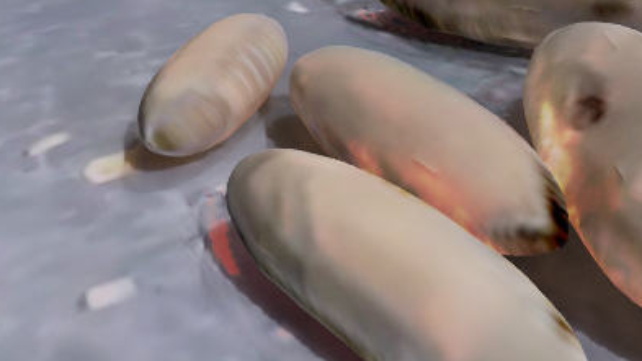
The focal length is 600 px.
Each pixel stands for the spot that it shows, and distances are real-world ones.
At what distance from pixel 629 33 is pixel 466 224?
6.2 centimetres

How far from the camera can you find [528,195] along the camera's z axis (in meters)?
0.12

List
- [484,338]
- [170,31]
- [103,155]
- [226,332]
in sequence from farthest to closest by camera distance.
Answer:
[170,31], [103,155], [226,332], [484,338]

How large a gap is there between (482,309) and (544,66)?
0.08 meters

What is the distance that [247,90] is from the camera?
153mm

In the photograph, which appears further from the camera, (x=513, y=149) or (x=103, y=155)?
(x=103, y=155)

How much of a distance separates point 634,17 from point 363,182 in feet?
0.35

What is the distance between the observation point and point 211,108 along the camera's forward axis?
0.14 meters

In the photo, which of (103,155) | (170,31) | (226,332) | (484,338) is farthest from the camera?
(170,31)

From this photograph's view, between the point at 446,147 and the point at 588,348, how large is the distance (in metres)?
0.04

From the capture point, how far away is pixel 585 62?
5.46 inches

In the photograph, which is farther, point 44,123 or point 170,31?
point 170,31

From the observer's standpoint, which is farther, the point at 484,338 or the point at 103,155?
the point at 103,155

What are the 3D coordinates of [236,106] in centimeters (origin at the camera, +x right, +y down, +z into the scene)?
(-2.2, -1.8, 15.0)

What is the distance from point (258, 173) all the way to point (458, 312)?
0.05 meters

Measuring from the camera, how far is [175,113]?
140mm

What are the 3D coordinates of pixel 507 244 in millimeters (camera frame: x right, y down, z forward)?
(35, 12, 119)

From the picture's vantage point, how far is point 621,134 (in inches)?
4.71

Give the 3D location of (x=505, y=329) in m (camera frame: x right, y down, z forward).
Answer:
(0.027, 0.022, 0.091)

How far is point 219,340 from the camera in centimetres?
11.3

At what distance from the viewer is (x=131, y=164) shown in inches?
6.06

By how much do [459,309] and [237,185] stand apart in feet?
0.16

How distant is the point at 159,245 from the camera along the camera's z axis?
5.18 inches
